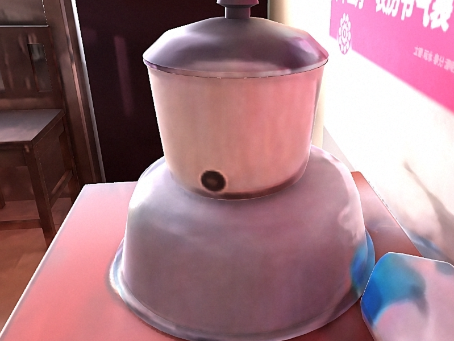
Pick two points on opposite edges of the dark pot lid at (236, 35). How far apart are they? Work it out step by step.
Actual size ≈ 14.1 cm
Edge pixels: (161, 35), (310, 35)
Size in pixels = 310 - 161 = 149 px
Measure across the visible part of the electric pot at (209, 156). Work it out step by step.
Actual size ≈ 15.1 cm
Edge pixels: (159, 129), (313, 129)
Size in pixels = 313 - 159 = 154 px
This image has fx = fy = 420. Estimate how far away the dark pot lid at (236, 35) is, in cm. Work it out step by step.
Depth = focal length × actual size / size in pixels = 420 × 14.1 / 149 = 39.7 cm
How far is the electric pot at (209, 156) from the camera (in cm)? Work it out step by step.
Depth = focal length × actual size / size in pixels = 420 × 15.1 / 154 = 41.2 cm
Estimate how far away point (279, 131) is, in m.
0.38
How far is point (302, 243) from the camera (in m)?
0.38
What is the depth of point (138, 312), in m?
0.40
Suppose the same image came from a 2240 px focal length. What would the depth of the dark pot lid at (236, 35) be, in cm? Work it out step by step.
Depth = focal length × actual size / size in pixels = 2240 × 14.1 / 149 = 212.0 cm
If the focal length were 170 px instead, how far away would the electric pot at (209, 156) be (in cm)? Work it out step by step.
Depth = focal length × actual size / size in pixels = 170 × 15.1 / 154 = 16.7 cm
